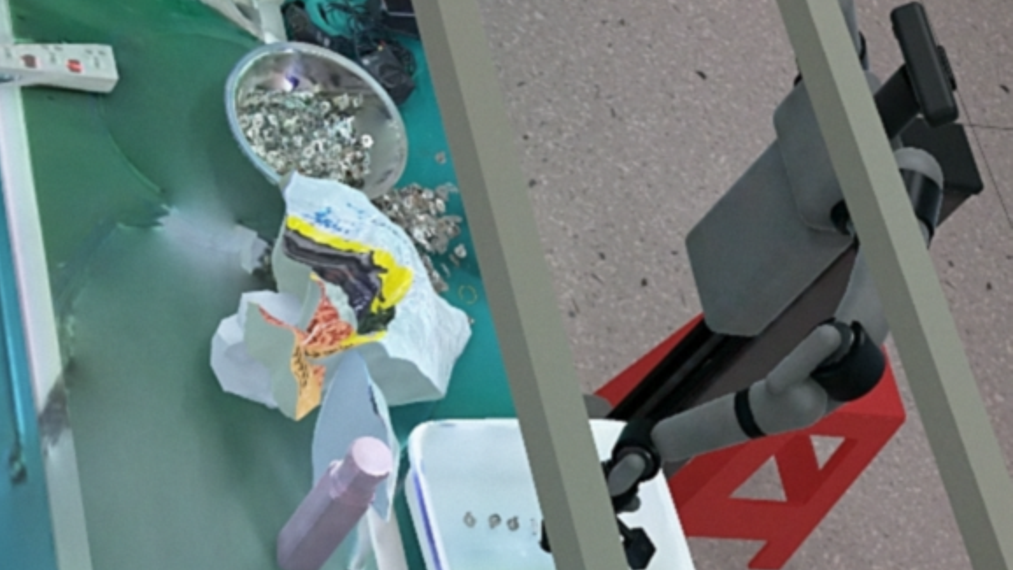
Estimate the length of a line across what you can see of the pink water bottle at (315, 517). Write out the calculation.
True size ≈ 7.0 cm
Edge pixels: (299, 505), (344, 538)
Size in pixels = sqrt((344 - 299)^2 + (538 - 505)^2) = 56 px
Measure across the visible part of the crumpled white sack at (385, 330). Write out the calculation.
True size ≈ 26.7 cm
Edge pixels: (277, 284), (455, 360)
Size in pixels = sqrt((455 - 277)^2 + (360 - 284)^2) = 194 px
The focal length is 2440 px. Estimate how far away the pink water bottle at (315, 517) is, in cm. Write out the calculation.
Depth = focal length * true size / size in pixels = 2440 * 7.0 / 56 = 305.0 cm
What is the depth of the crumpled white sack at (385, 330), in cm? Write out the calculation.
Depth = focal length * true size / size in pixels = 2440 * 26.7 / 194 = 335.8 cm
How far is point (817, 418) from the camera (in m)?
2.929
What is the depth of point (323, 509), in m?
2.933
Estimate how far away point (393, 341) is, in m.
3.124
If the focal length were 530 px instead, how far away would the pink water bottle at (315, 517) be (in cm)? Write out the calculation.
Depth = focal length * true size / size in pixels = 530 * 7.0 / 56 = 66.2 cm
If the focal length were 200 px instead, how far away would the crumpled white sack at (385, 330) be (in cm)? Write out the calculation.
Depth = focal length * true size / size in pixels = 200 * 26.7 / 194 = 27.5 cm
